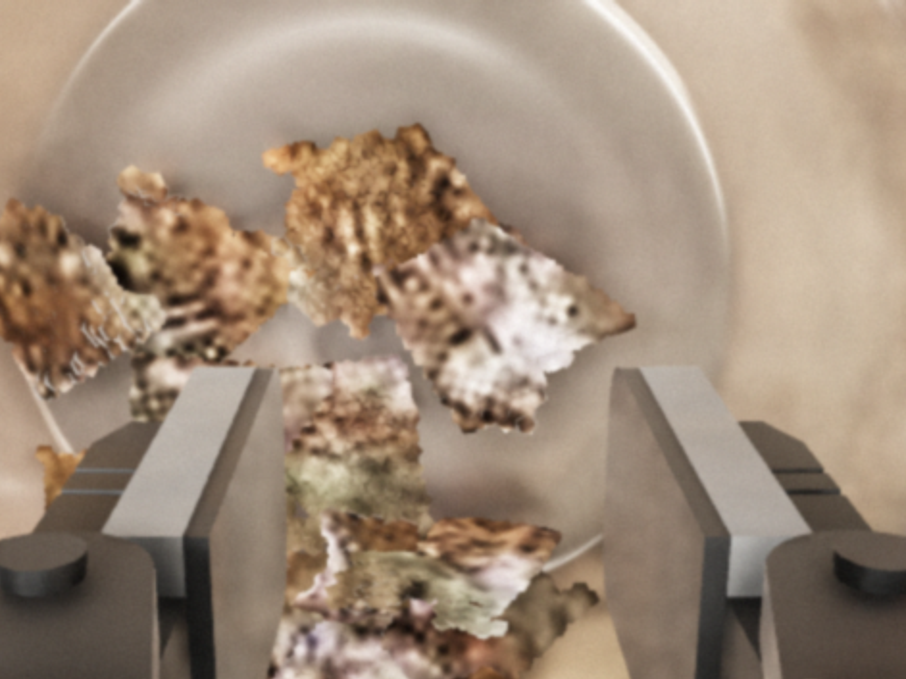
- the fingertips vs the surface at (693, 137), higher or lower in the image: Lower.
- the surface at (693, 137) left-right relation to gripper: Right.
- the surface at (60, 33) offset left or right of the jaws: Left by 3.8 cm.
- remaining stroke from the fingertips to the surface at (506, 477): 4.3 cm.
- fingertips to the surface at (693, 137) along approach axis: 4.1 cm.
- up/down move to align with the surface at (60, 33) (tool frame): Up by 3.5 cm.
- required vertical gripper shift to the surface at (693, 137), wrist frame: Up by 2.4 cm.
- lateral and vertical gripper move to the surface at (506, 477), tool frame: Right by 0.8 cm; down by 1.5 cm.
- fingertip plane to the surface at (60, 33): 3.8 cm.
